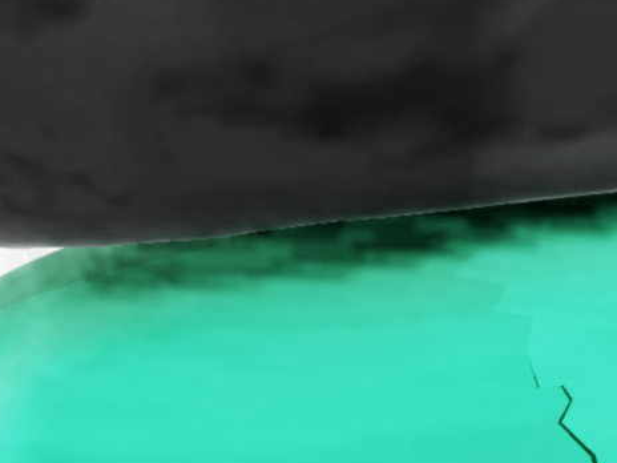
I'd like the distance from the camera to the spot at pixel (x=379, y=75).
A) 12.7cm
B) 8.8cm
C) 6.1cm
B) 8.8cm
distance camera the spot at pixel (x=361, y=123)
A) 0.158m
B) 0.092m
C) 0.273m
B) 0.092m
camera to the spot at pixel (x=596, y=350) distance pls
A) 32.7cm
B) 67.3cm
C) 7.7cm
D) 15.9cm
C) 7.7cm
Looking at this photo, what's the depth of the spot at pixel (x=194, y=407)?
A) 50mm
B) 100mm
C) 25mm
B) 100mm
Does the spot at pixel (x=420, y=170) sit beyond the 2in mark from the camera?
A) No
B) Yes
B) Yes
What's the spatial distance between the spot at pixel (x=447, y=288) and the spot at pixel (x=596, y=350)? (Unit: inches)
0.9in
